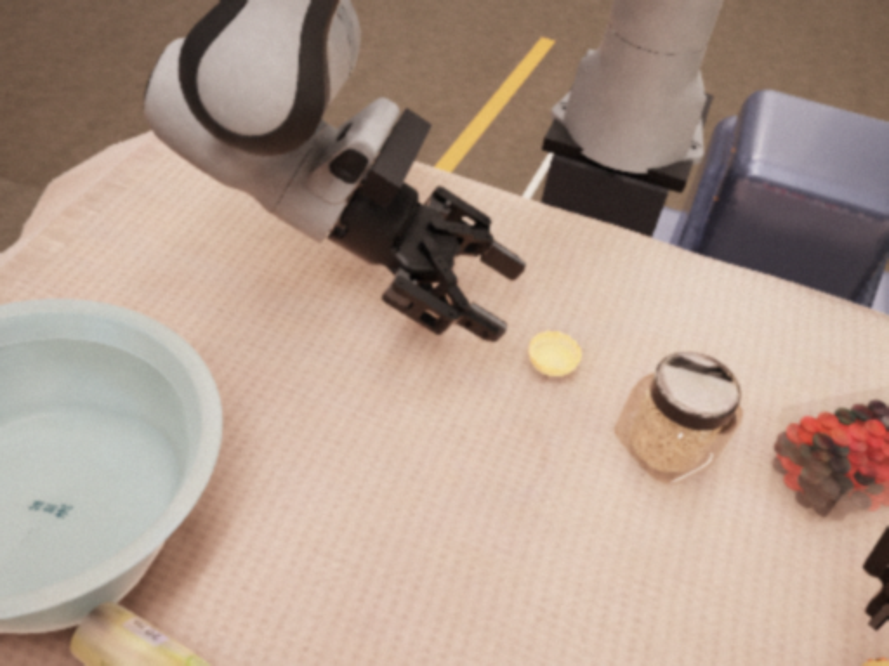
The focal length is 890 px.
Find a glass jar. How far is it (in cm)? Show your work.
Position in the image: (643, 425)
Edges: (620, 412), (722, 452)
Size in pixels = sqrt((722 - 620)^2 + (452 - 412)^2) = 110 px
Actual size: about 8.8 cm
Depth = focal length * actual size / size in pixels = 890 * 8.8 / 110 = 71.2 cm
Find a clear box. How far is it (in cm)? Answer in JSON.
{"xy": [834, 515], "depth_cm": 70.4}
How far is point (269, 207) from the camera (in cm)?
71.4
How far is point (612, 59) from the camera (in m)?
0.959
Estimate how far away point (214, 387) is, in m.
0.633
